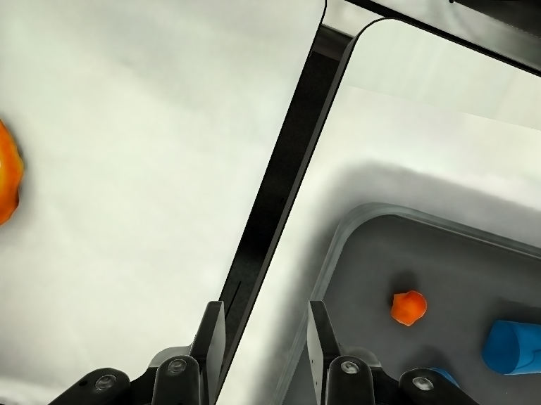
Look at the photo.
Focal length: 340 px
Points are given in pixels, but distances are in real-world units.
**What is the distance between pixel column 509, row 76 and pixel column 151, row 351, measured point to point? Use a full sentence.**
Measured point to point, pixel column 509, row 76 and pixel column 151, row 351 are 28.2 cm apart.

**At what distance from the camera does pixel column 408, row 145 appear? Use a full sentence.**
Seen from the camera, pixel column 408, row 145 lies at a depth of 19.5 cm.

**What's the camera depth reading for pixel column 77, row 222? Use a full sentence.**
The estimated depth of pixel column 77, row 222 from the camera is 21.7 cm.

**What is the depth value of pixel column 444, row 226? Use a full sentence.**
From the lens, pixel column 444, row 226 is about 18.0 cm away.

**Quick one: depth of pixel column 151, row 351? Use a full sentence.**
Looking through the camera, pixel column 151, row 351 is about 24.0 cm away.

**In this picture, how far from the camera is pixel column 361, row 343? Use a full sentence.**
The scene depth at pixel column 361, row 343 is 22.3 cm.

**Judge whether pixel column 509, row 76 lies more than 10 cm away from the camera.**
yes

